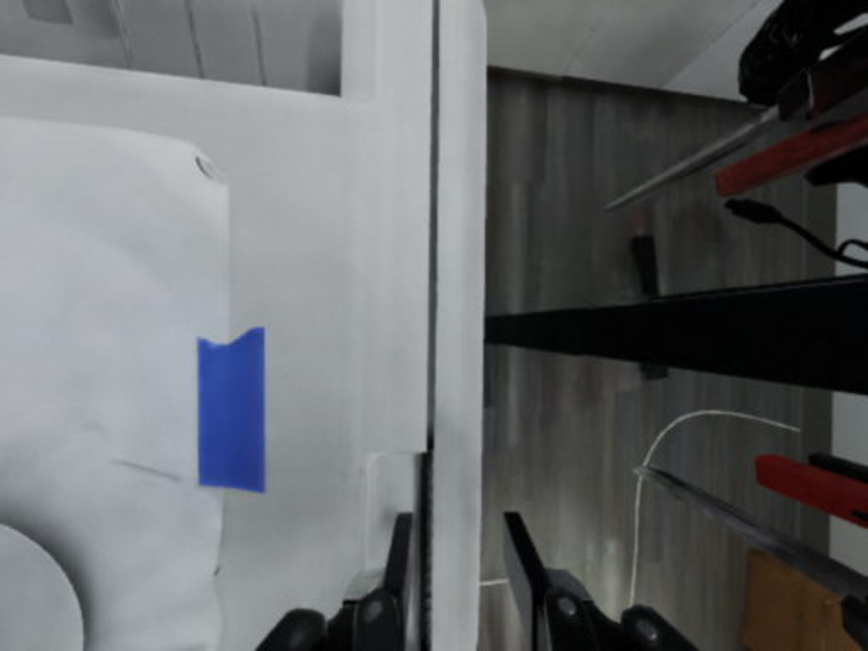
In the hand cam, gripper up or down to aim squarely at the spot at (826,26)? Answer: Up
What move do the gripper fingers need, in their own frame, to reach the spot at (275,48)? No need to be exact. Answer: Left by 0.11 m, then up by 0.27 m, then forward by 0.05 m
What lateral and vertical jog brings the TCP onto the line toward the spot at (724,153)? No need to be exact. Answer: Right by 0.15 m, then up by 0.19 m
